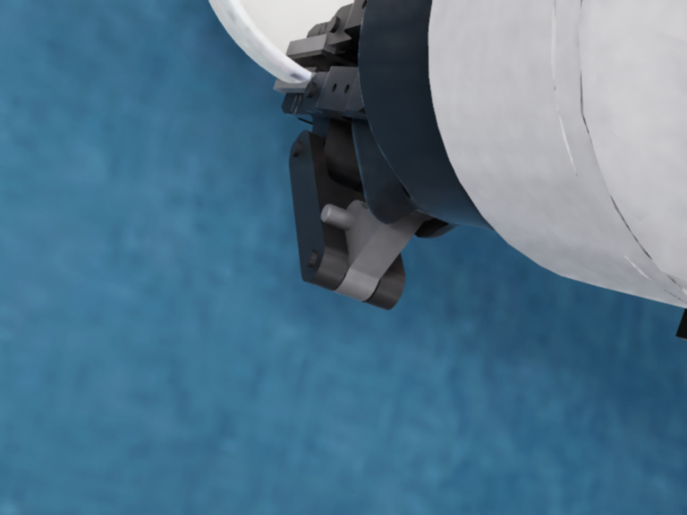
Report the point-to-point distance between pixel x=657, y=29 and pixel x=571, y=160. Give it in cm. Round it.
3
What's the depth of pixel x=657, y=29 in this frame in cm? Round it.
14
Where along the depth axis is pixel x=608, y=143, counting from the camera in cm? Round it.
15
